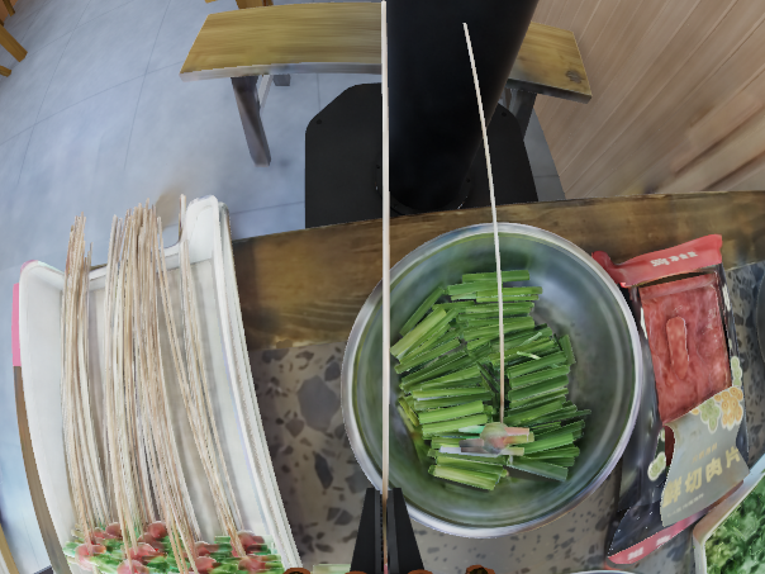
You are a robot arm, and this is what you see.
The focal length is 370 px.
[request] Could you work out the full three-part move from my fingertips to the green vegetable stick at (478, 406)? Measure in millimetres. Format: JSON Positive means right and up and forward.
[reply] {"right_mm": 71, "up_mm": 22, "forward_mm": 95}
